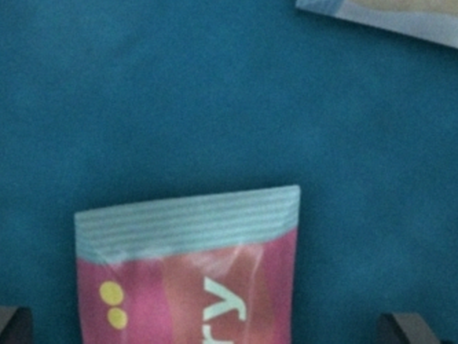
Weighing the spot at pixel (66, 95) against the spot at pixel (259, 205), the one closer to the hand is the spot at pixel (259, 205).
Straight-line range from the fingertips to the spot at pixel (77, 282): three centimetres.
